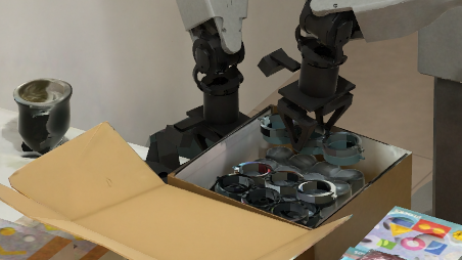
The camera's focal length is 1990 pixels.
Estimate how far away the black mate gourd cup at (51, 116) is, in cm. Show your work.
True size ≈ 8.7 cm
Opposite edges: (18, 116), (70, 116)
Size in the image = 70 − 18 = 52 px
Distance from the camera = focal length × true size ÷ size in the image = 1990 × 8.7 ÷ 52 = 332.9 cm
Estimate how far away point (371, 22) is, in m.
2.871
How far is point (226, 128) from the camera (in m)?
3.173
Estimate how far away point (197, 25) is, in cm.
314.2
